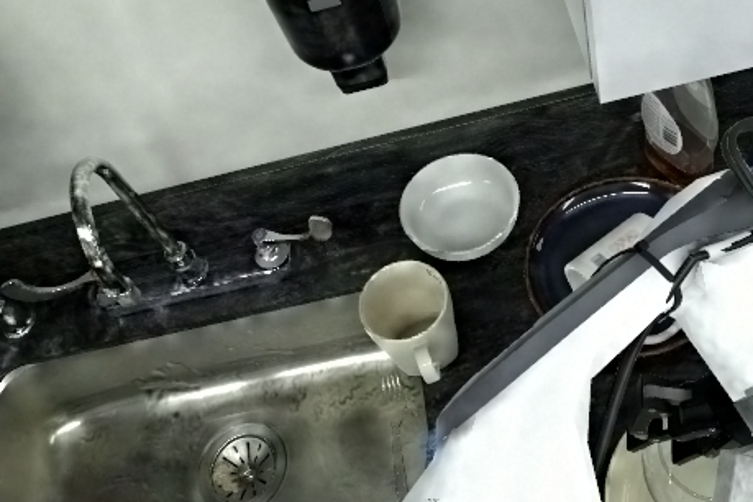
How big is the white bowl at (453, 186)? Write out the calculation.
Real size: about 14.2 cm
Edge pixels: (419, 247), (502, 164)
Size in pixels = sqrt((502 - 419)^2 + (247 - 164)^2) = 117 px
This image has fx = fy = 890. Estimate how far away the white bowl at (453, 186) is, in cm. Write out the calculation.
Distance = focal length * real size / size in pixels = 890 * 14.2 / 117 = 108.0 cm
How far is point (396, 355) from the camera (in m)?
0.895
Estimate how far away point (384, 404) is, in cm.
110.0
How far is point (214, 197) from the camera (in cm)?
107.4
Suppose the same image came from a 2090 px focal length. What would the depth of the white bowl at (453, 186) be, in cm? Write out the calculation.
Distance = focal length * real size / size in pixels = 2090 * 14.2 / 117 = 253.7 cm
